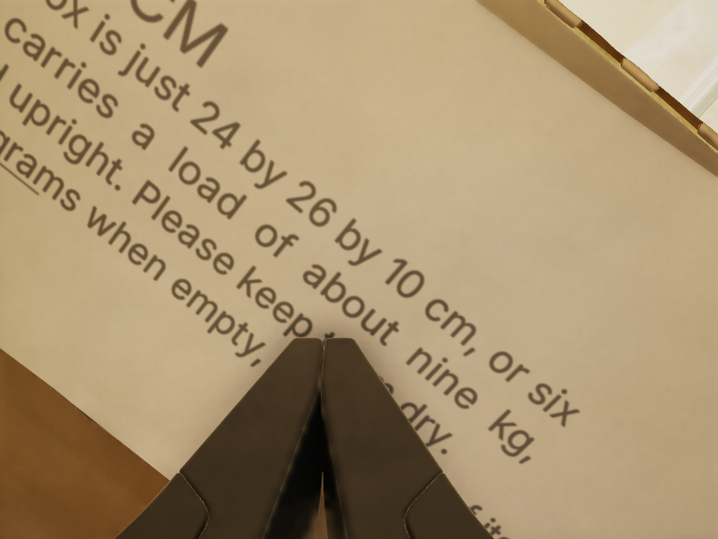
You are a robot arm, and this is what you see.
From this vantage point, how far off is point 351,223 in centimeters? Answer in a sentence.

The camera is separated from point 351,223 by 11.6 cm.

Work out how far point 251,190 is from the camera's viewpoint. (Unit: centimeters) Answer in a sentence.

From the lens, point 251,190 is about 11.7 cm away.

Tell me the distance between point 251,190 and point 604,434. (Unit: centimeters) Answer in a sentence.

From point 251,190 to point 604,434 it is 6.1 cm.

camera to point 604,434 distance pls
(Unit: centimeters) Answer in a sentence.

The distance between the lens and point 604,434 is 11.8 cm.

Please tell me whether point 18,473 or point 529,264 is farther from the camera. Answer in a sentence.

Given point 18,473 and point 529,264, the farther one from the lens is point 18,473.

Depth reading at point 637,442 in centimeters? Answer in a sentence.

The camera is separated from point 637,442 by 11.7 cm.

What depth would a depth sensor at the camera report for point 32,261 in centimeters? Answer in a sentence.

Point 32,261 sits 12.6 cm from the camera.

